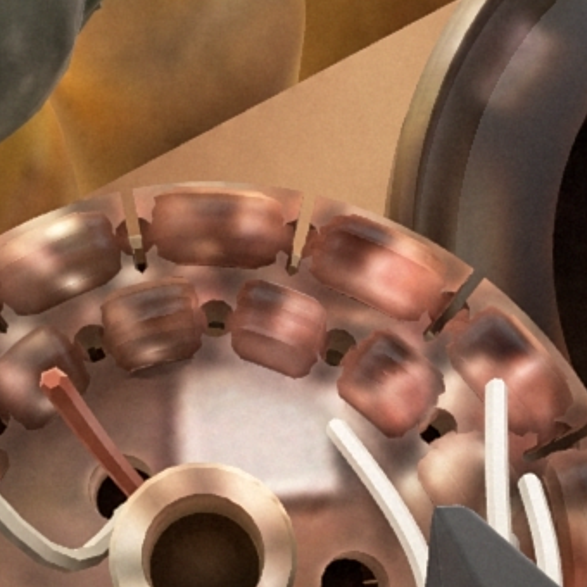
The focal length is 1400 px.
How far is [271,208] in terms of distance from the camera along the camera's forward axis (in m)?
0.215

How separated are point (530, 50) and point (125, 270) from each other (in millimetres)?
99

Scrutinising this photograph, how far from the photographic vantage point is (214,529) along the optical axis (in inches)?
4.91

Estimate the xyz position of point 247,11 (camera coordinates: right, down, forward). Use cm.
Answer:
(-1.1, -6.9, 34.1)

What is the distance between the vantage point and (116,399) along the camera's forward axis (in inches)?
8.15

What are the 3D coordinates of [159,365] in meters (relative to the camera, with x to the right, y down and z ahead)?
(-0.020, 0.011, 0.208)

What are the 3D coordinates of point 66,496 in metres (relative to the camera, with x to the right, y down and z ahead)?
(-0.033, 0.030, 0.203)

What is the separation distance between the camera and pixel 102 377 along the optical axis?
0.682 ft

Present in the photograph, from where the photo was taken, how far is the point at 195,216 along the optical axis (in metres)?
0.212

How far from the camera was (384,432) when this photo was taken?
0.207 m

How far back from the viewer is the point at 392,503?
0.198 metres

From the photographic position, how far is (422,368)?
208 mm

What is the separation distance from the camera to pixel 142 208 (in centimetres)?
21.5
